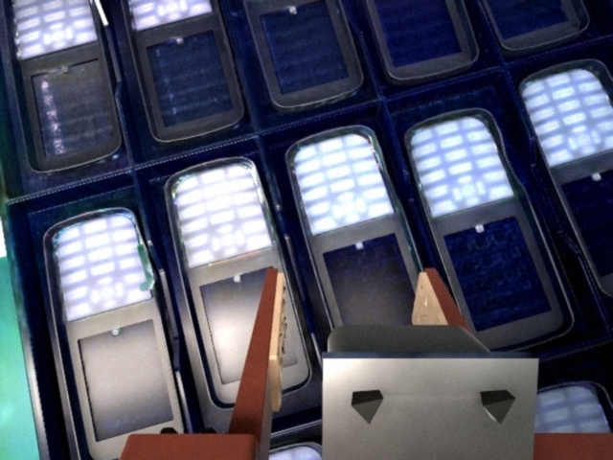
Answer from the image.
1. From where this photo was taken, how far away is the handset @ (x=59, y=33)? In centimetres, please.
Estimated at 23.2 centimetres.
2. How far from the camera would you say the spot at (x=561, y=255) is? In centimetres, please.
20.6 centimetres, roughly.
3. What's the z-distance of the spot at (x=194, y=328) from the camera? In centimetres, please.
The spot at (x=194, y=328) sits about 20.1 centimetres away.
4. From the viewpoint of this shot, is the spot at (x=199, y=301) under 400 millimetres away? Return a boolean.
true
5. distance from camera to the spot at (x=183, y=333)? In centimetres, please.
It's about 20.8 centimetres away.
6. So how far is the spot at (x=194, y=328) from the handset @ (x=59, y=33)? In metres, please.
0.182 metres or so.
